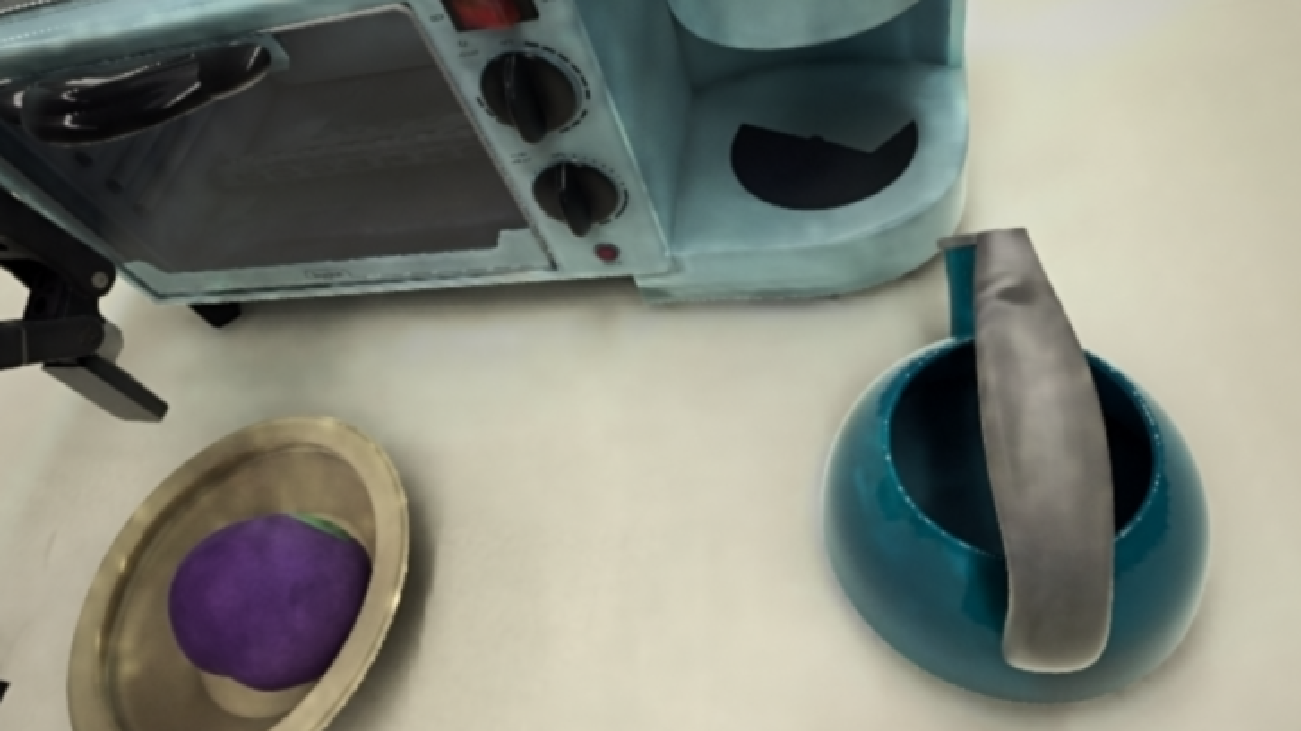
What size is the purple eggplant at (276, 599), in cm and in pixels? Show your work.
Physical size ≈ 7.2 cm
Edge pixels: (179, 564), (352, 627)
Apparent size = sqrt((352 - 179)^2 + (627 - 564)^2) = 184 px
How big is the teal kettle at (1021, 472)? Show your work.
Physical size ≈ 11.7 cm
Edge pixels: (853, 603), (1139, 381)
Apparent size = sqrt((1139 - 853)^2 + (603 - 381)^2) = 362 px
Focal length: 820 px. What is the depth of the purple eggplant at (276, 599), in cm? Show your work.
Depth = focal length * physical size / apparent size = 820 * 7.2 / 184 = 32.1 cm
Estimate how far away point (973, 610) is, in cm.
24.0
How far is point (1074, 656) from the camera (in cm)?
20.8
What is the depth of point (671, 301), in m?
0.407
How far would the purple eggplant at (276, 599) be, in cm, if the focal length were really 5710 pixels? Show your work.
Depth = focal length * physical size / apparent size = 5710 * 7.2 / 184 = 223.4 cm
